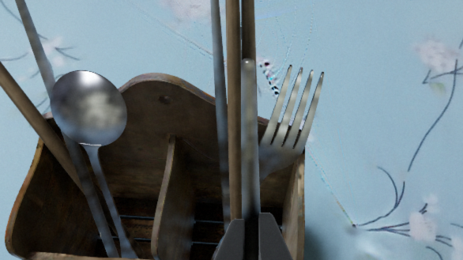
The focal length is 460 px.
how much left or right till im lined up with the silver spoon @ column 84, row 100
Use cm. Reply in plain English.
I need to move sideways to line up with the silver spoon @ column 84, row 100, and the move is 7.6 centimeters to the left.
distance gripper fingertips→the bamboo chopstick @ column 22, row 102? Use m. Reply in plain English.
Straight-line range from the fingertips to the bamboo chopstick @ column 22, row 102: 0.162 meters.
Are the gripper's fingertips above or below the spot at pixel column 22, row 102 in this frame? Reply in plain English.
The gripper's fingertips appear below the spot at pixel column 22, row 102 in the frame.
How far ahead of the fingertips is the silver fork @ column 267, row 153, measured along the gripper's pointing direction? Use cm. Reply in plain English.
Along the gripper's pointing direction, the silver fork @ column 267, row 153 lies ahead of the fingertips by 10.8 centimeters.
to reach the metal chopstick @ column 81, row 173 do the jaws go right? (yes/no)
no
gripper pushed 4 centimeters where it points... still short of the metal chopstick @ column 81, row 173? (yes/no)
yes
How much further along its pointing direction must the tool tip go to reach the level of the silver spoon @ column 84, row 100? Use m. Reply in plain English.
Along where the gripper points, the separation between its tips and the silver spoon @ column 84, row 100 is 0.096 meters.
